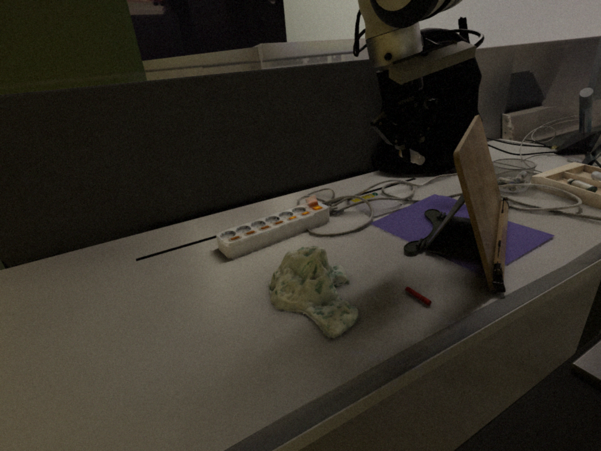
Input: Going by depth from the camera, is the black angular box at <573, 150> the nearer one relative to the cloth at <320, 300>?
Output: no
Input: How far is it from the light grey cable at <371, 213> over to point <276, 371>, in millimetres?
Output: 548 millimetres
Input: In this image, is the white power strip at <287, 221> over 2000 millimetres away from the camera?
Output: no
